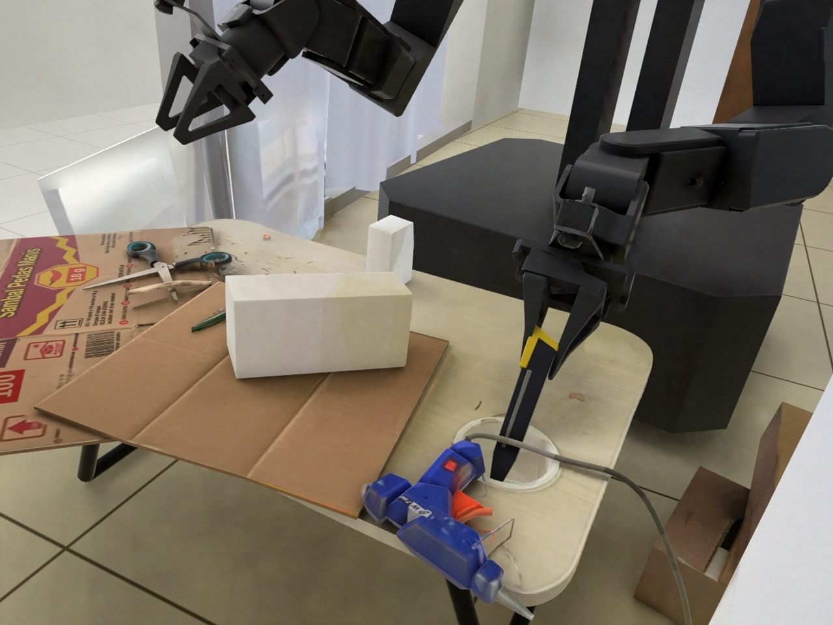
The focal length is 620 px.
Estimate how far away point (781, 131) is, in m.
0.640
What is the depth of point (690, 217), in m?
1.004
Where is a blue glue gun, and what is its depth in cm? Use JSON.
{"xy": [425, 512], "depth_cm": 39.2}
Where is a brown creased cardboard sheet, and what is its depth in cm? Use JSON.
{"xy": [333, 415], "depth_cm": 49.9}
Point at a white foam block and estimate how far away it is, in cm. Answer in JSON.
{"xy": [275, 342], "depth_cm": 51.9}
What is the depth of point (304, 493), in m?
0.422
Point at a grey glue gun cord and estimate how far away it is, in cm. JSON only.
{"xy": [686, 612], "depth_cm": 50.9}
